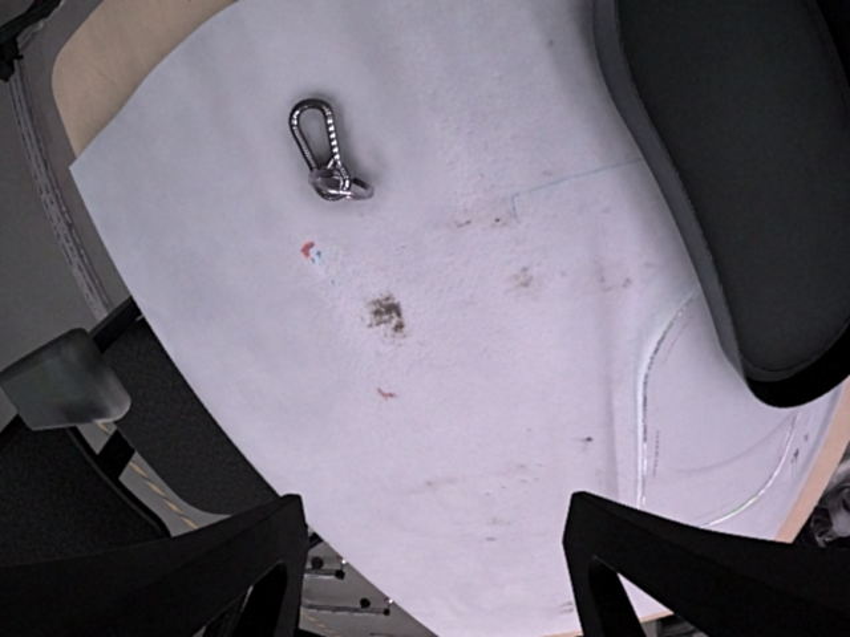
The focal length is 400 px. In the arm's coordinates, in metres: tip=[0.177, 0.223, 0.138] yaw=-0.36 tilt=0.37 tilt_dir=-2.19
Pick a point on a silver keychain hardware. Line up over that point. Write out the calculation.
Silver keychain hardware: pixel (360, 183)
Where the gripper would land: (457, 262)
Gap right in the image ≈ -0.045 m
Gap up in the image ≈ 0.039 m
Image right, in the arm's axes = (cos(yaw), sin(yaw)) = (cos(-0.36), sin(-0.36)) = (0.936, -0.352)
Image up, in the arm's axes = (-sin(yaw), cos(yaw)) = (0.352, 0.936)
Move = gap right * image right + gap up * image up = -0.045 * (0.936, -0.352) + 0.039 * (0.352, 0.936) = (-0.028, 0.052) m
Goal = tip + move = (0.177, 0.223) + (-0.028, 0.052) = (0.149, 0.275) m
Length of the move = sqrt((-0.028)^2 + 0.052^2) = 0.059 m
Already lined up (within 0.02 m)? 0.059 >= 0.02, so no
